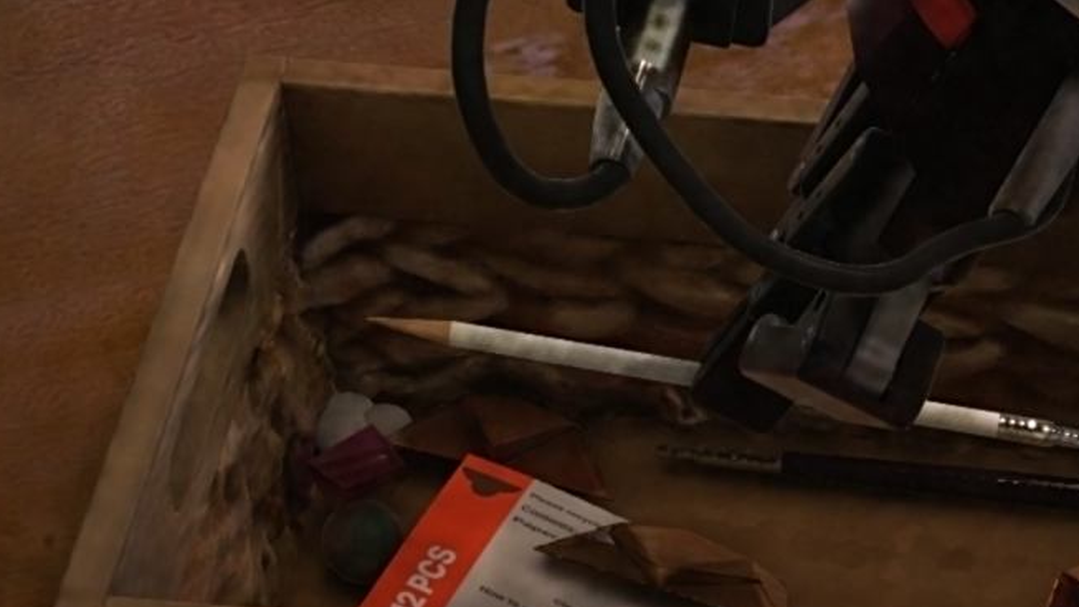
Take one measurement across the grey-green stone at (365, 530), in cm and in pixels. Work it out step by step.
Real span ≈ 2.2 cm
Edges: (337, 571), (384, 504)
Span in pixels = √((384 - 337)² + (571 - 504)²) = 82 px
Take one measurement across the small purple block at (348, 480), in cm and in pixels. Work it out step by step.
Real span ≈ 2.3 cm
Edges: (324, 497), (394, 450)
Span in pixels = √((394 - 324)² + (497 - 450)²) = 84 px
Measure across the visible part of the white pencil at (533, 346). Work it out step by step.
Real span ≈ 8.0 cm
Edges: (367, 319), (695, 374)
Span in pixels = √((695 - 367)² + (374 - 319)²) = 333 px
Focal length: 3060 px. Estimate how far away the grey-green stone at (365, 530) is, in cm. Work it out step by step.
Depth = focal length · real span / span in pixels = 3060 · 2.2 / 82 = 82.1 cm
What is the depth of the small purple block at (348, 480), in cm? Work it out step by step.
Depth = focal length · real span / span in pixels = 3060 · 2.3 / 84 = 83.8 cm
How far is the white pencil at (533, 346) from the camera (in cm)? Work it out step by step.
Depth = focal length · real span / span in pixels = 3060 · 8.0 / 333 = 73.5 cm
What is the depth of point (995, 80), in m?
0.595
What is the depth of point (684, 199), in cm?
50.4
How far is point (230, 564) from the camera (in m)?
0.771
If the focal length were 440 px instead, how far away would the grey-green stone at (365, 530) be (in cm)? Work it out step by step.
Depth = focal length · real span / span in pixels = 440 · 2.2 / 82 = 11.8 cm
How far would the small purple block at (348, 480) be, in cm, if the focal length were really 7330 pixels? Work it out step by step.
Depth = focal length · real span / span in pixels = 7330 · 2.3 / 84 = 200.7 cm
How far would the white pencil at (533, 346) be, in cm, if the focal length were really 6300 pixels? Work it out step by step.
Depth = focal length · real span / span in pixels = 6300 · 8.0 / 333 = 151.4 cm
